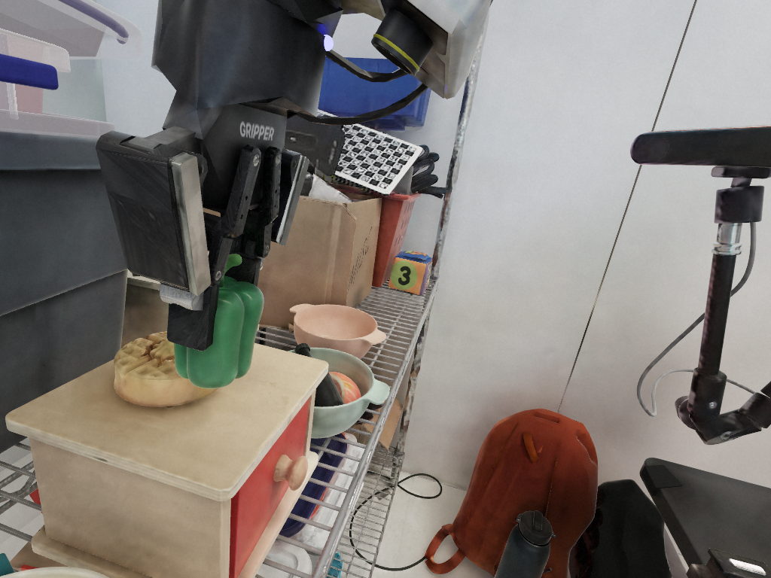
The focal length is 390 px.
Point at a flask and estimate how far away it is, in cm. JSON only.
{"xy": [523, 556], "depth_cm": 87.0}
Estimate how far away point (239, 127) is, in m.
0.170
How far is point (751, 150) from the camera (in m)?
0.298
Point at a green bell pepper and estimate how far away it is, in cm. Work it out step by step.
Location: (208, 372)
Edges: (194, 385), (255, 286)
Span in pixels = √((255 − 194)² + (385 − 286)²) = 116 px
Physical span ≈ 6.3 cm
Depth = focal length × physical span / span in pixels = 390 × 6.3 / 116 = 21.2 cm
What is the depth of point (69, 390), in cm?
25.7
